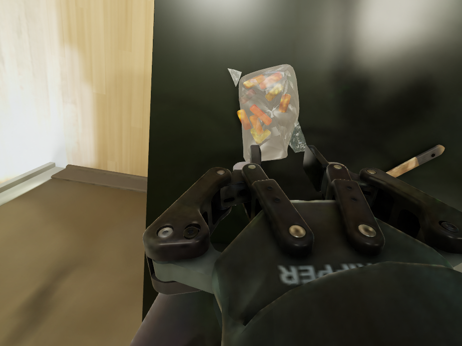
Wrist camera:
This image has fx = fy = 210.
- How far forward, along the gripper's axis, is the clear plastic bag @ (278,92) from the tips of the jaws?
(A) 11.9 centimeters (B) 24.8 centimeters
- A
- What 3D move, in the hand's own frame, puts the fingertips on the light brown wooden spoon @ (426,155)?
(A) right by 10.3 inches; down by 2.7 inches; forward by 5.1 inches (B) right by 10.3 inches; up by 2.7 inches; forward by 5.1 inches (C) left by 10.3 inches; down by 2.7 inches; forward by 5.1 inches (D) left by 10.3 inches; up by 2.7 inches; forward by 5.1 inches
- A
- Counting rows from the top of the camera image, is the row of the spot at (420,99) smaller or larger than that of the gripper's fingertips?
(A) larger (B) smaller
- B
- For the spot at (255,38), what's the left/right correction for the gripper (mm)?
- left by 12 millimeters
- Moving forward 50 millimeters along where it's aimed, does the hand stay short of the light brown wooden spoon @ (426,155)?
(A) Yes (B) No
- A
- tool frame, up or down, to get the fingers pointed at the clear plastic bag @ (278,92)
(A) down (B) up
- B
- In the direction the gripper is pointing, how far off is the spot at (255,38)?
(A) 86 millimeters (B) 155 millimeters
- B
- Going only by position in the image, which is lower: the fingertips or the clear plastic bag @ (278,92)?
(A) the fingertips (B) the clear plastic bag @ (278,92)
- A
